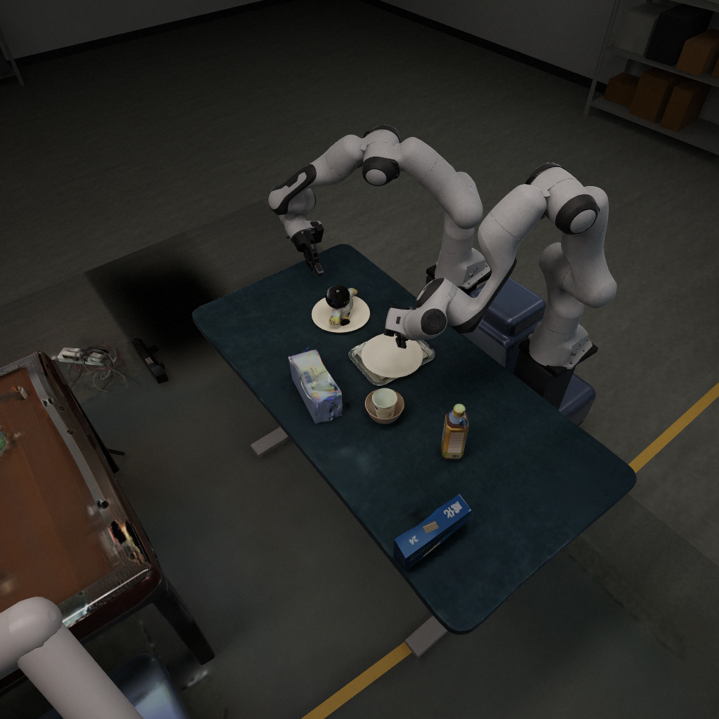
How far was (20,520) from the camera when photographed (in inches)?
61.47

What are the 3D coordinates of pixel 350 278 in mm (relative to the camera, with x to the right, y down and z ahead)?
(-37, -317, 2241)

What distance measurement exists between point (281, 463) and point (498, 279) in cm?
143.2

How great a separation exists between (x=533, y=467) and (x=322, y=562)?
0.993 meters

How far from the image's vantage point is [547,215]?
1436 millimetres

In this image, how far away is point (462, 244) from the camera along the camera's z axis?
80.72 inches

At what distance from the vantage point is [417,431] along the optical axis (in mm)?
1743

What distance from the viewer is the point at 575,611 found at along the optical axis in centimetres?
210.0

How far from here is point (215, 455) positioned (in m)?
2.574

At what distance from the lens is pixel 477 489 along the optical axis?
160.8 cm

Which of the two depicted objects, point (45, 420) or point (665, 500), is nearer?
point (45, 420)

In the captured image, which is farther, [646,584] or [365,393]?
[646,584]

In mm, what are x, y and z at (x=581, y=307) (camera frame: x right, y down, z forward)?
(683, -161, 1760)

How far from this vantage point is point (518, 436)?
1.727m

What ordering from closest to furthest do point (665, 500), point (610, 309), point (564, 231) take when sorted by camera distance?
point (564, 231), point (665, 500), point (610, 309)

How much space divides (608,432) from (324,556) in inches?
55.50

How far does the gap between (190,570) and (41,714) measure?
62.6 cm
